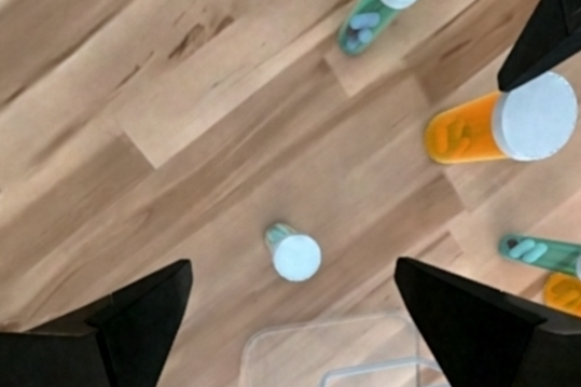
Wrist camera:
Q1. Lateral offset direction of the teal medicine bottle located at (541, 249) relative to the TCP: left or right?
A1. right

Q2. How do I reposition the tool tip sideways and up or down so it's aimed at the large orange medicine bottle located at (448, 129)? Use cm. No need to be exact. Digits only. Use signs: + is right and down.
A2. [11, -5]

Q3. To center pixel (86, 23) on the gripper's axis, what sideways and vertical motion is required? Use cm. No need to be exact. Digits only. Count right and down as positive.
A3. [-13, -12]

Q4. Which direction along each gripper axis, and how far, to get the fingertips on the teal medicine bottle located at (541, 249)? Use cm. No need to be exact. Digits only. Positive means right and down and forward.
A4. [19, 3, 9]

